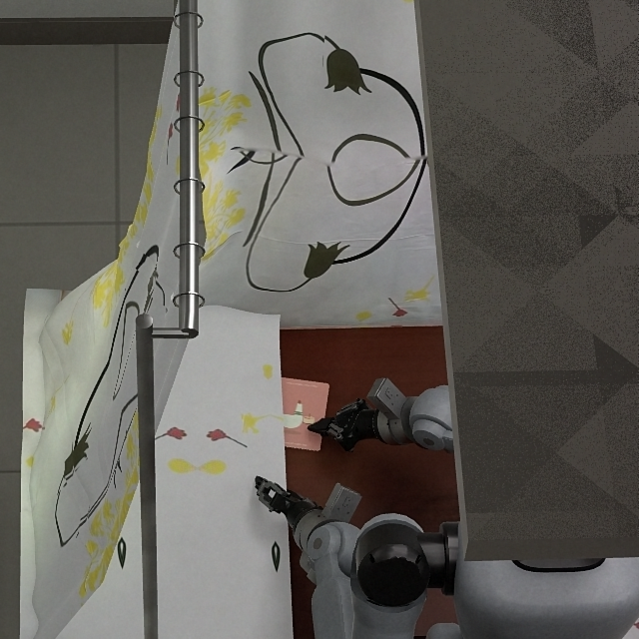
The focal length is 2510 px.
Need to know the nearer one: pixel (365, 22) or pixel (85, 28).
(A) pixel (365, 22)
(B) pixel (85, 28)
(A)
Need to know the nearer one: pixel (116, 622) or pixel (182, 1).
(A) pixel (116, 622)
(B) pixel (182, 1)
(B)
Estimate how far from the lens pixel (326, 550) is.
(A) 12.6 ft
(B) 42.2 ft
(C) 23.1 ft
(A)
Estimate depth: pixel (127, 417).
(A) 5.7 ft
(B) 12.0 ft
(B)
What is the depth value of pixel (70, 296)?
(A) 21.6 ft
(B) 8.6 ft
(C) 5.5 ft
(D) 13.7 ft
(D)
